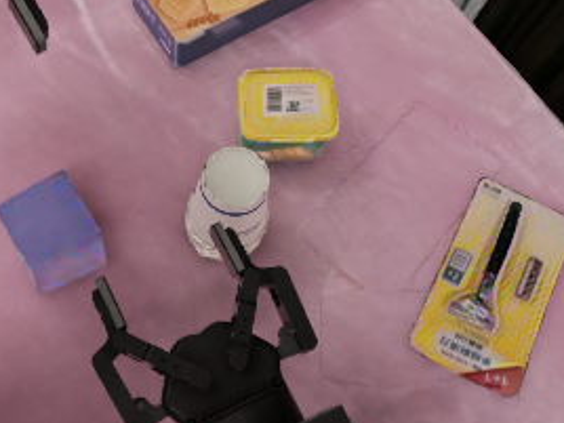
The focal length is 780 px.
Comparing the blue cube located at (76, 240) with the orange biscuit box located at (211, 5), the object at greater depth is the orange biscuit box.
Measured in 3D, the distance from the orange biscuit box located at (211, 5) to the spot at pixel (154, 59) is 8.2 cm.
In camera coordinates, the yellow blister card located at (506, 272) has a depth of 75.7 cm.
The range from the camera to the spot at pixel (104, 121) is 75.6 cm.
